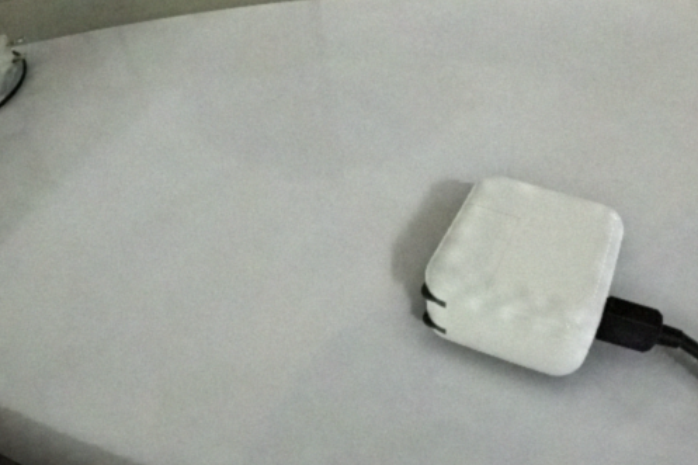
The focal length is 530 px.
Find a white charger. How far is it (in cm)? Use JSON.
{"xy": [537, 311], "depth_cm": 11.5}
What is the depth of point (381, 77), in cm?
24.8
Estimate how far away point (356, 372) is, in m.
0.133
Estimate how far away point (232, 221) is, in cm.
17.7
